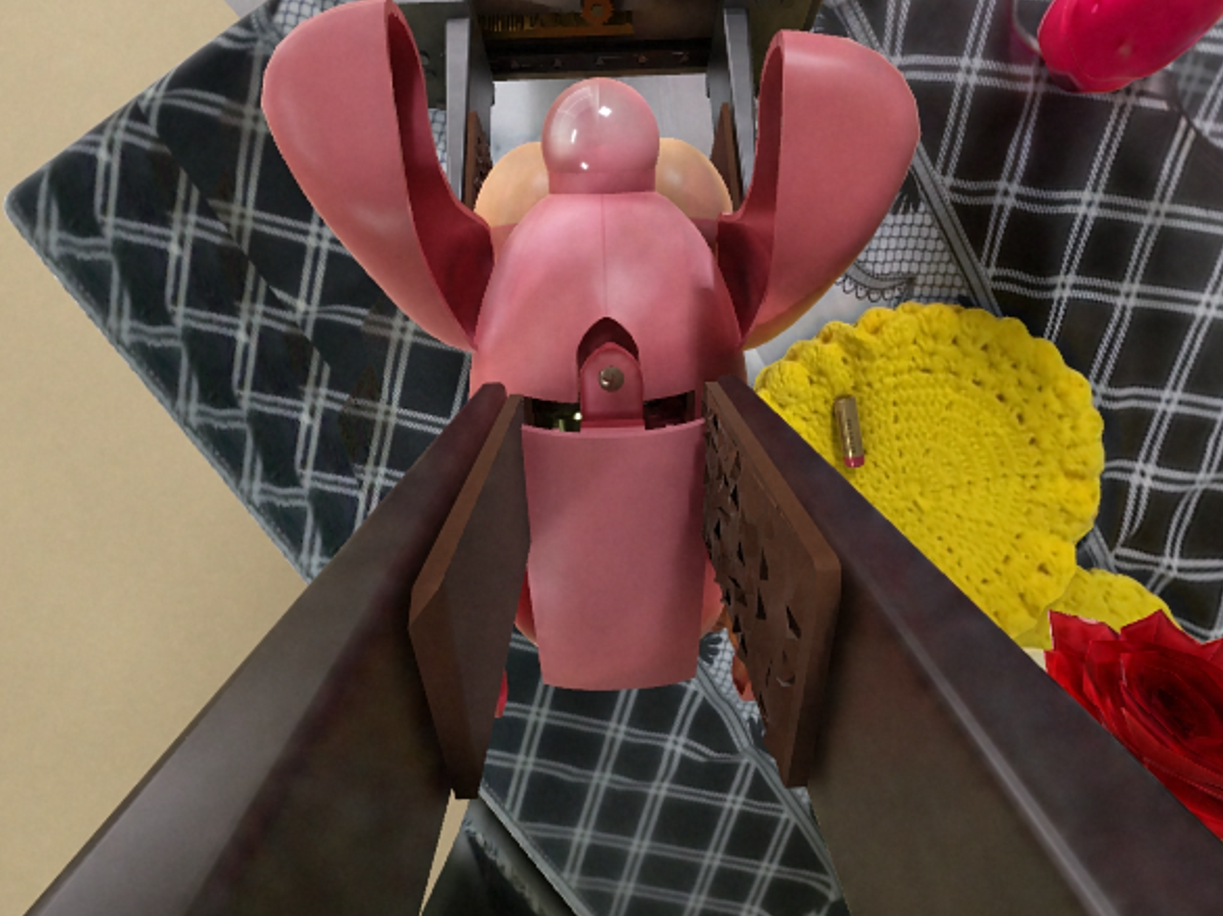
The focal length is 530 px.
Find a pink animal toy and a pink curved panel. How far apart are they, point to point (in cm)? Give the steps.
Pink animal toy: pixel (524, 303), depth: about 9.1 cm
Pink curved panel: pixel (602, 589), depth: about 8.8 cm
Offset across the image: about 5.0 cm
Depth offset = 9.1 - 8.8 = 0.3 cm
Straight-line distance = sqrt(offset across the image^2 + depth offset^2) = sqrt(5.0^2 + 0.3^2) = 5.0 cm
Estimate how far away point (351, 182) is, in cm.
6.3
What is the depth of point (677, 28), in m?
0.182
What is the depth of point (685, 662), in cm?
10.0
